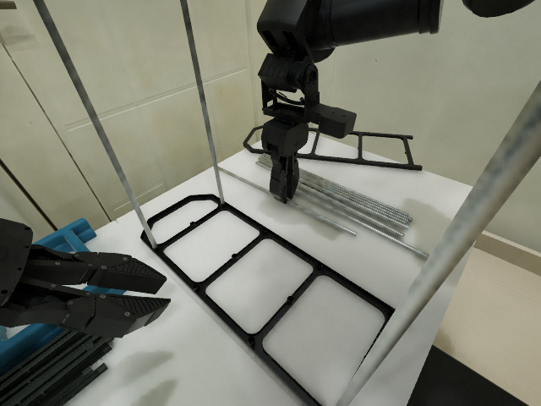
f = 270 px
Relative to the camera, the spot at (x=30, y=224) sits at a depth of 676 mm.
Comparing how far the silver metal rod at (x=475, y=213) and the spot at (x=297, y=14) are from the camera, the farther is the spot at (x=297, y=14).
The estimated depth of the dark grey rod at (x=69, y=384) from the camera is 344 mm.
Along the camera's viewing axis, the spot at (x=361, y=13) is 376 mm out.
In camera coordinates, the spot at (x=492, y=348) has a depth of 932 mm.
Ranking the spot at (x=494, y=320) and the spot at (x=429, y=133) by depth, the farther comes out as the spot at (x=429, y=133).
